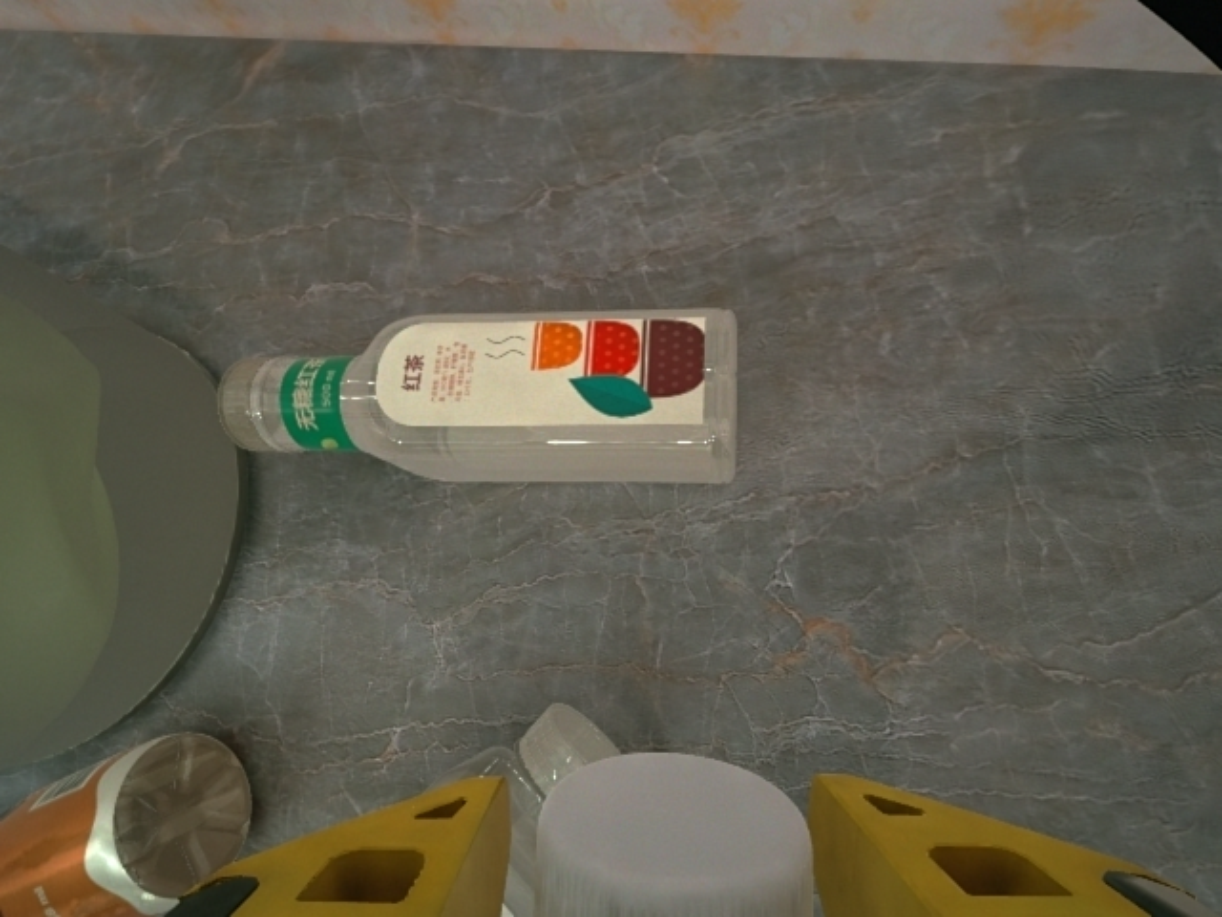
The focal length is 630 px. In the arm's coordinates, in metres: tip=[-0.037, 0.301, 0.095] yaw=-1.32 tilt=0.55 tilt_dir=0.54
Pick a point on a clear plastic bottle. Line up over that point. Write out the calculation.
Clear plastic bottle: at (673, 375)
Going straight down, the gripper lands at: (697, 686)
Error right in the image ≈ -0.002 m
Error up in the image ≈ 0.103 m
Image right, in the arm's axes = (cos(yaw), sin(yaw)) = (cos(-1.32), sin(-1.32)) = (0.248, -0.969)
Image up, in the arm's axes = (-sin(yaw), cos(yaw)) = (0.969, 0.248)
Move = error right · image right + error up · image up = -0.002 · (0.248, -0.969) + 0.103 · (0.969, 0.248) = (0.099, 0.027) m
Target = tip + move = (-0.037, 0.301) + (0.099, 0.027) = (0.062, 0.328) m
Length of the move = √(0.099² + 0.027²) = 0.103 m
Lined up to begin with (within 0.02 m)? 0.103 ≥ 0.02, so no
